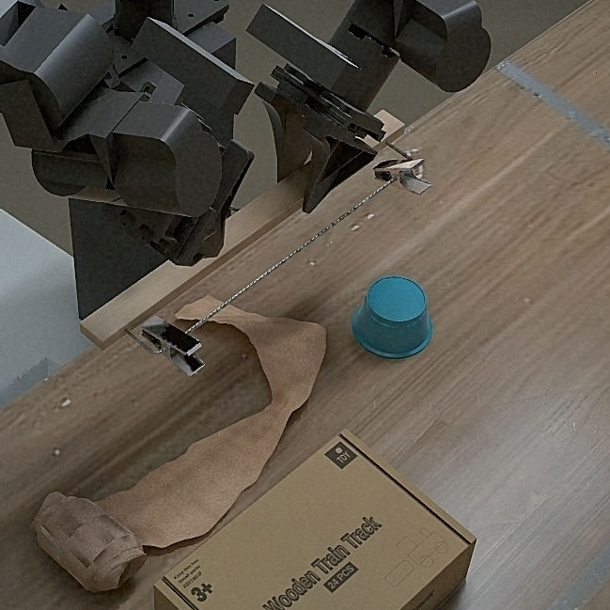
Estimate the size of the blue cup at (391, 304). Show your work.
Physical size ≈ 7.7 cm
Endpoints: (391, 275), (391, 358)
Apparent size = 358 − 275 = 83 px
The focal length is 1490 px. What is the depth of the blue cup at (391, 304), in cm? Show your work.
Depth = focal length × physical size ÷ apparent size = 1490 × 7.7 ÷ 83 = 138.2 cm
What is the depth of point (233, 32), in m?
2.95
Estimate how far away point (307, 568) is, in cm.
114.6
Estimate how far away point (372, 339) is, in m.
1.36
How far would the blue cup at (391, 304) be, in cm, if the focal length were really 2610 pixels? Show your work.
Depth = focal length × physical size ÷ apparent size = 2610 × 7.7 ÷ 83 = 242.1 cm
